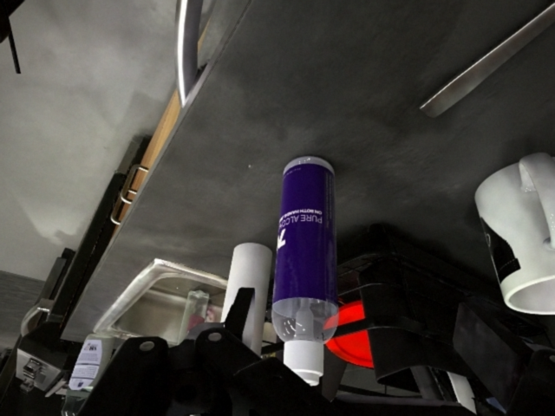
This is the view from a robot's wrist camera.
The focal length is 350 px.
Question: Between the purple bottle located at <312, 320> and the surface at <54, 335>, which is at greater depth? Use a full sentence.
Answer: Out of the purple bottle located at <312, 320> and the surface at <54, 335>, the one further from the camera is the surface at <54, 335>.

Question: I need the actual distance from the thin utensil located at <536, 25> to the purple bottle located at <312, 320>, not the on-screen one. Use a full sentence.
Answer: Measured in 3D, the distance from the thin utensil located at <536, 25> to the purple bottle located at <312, 320> is 8.7 in.

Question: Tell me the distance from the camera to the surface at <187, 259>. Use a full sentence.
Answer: The distance between the lens and the surface at <187, 259> is 19.9 in.

